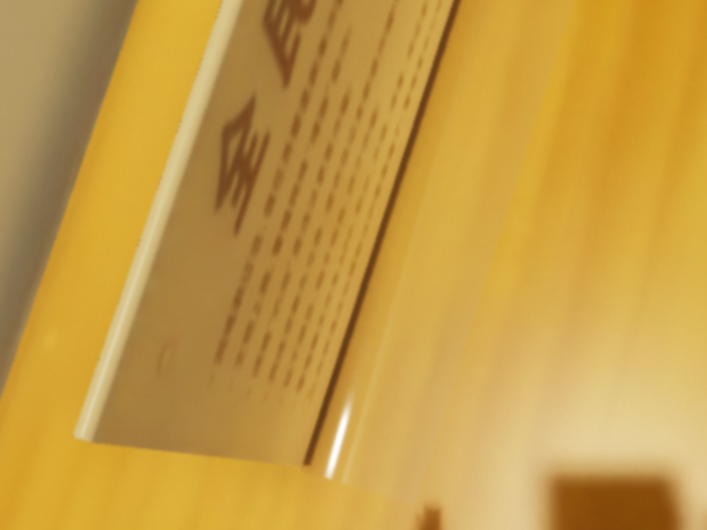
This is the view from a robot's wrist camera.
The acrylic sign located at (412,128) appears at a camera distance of 25 cm.
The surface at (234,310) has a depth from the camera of 18 cm.
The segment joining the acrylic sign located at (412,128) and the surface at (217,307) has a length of 9 cm.
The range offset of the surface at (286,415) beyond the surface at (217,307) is 5 cm.
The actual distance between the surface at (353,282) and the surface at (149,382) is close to 9 cm.
